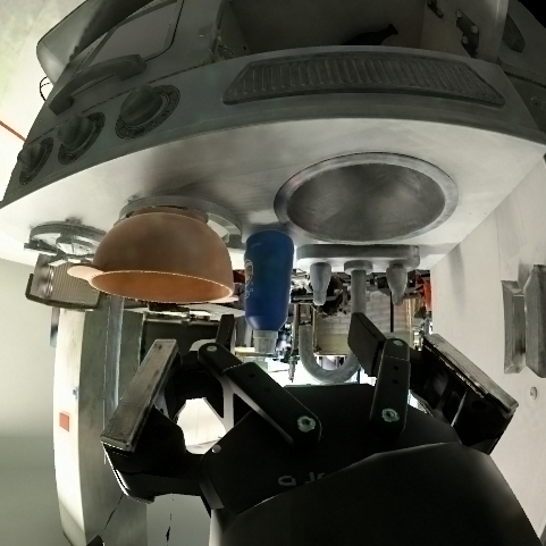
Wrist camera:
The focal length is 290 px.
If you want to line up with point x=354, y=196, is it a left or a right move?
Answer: right
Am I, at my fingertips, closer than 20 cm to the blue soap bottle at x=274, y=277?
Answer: yes
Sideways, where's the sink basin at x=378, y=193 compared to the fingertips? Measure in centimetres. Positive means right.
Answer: +11.5
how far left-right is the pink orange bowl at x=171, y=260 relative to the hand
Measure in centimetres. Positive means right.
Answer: -7.4
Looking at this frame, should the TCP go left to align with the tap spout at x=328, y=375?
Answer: no
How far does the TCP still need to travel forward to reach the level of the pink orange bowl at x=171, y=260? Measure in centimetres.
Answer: 1.8
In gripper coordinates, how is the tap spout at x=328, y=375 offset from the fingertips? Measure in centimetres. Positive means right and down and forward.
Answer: [+8.0, +13.1, +12.4]
